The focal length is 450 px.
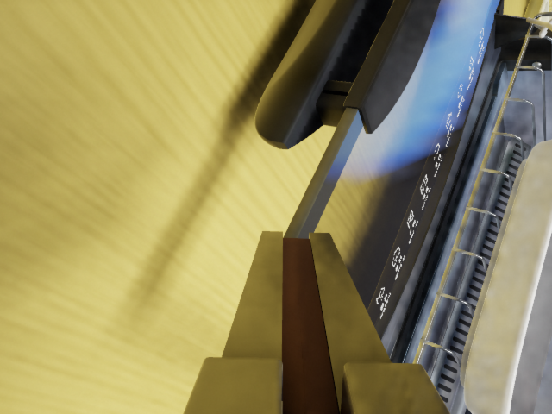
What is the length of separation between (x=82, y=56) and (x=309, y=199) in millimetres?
68

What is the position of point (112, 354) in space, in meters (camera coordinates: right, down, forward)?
(-0.050, 0.045, 0.139)

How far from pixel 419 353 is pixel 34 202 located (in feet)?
0.512

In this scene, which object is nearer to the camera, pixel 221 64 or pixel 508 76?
pixel 221 64

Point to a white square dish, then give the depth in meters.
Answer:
(551, 219), 0.190 meters

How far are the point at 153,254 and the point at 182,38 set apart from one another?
6.7 cm

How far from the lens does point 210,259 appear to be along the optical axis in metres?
0.166

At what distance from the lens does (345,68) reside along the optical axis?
0.149 m

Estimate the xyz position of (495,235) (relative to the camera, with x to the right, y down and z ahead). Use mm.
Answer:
(160, 21, 330)

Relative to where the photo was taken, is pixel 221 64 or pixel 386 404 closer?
pixel 386 404

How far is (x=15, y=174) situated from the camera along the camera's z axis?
108mm

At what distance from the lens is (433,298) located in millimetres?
279

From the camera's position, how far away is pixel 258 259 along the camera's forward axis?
2.71 inches

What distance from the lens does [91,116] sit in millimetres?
120

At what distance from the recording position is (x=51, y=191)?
115 mm

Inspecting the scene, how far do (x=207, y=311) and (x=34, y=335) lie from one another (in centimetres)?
6.3

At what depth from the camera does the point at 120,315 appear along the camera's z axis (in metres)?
0.138

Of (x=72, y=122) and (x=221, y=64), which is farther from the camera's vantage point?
(x=221, y=64)
